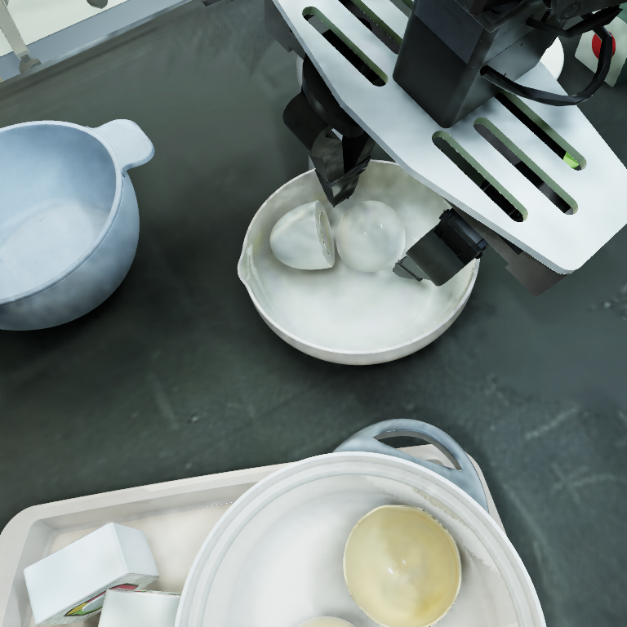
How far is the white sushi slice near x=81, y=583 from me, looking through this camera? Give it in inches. 8.1
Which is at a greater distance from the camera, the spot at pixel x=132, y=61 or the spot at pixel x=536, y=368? spot at pixel x=132, y=61
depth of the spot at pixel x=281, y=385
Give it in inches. 10.9
